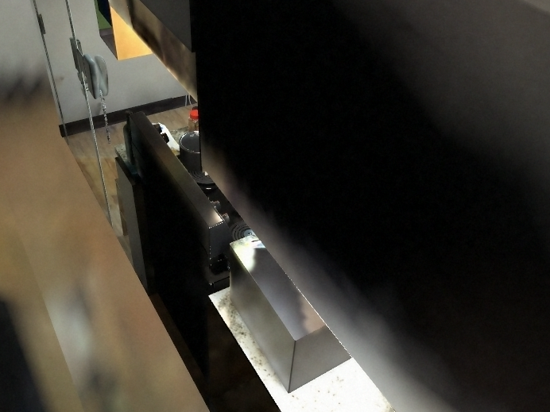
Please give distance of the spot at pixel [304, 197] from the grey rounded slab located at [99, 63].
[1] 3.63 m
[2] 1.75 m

2

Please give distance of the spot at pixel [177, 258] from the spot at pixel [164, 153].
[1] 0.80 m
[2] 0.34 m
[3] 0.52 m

3

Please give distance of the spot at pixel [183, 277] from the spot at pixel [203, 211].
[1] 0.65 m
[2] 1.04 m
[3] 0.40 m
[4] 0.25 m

1

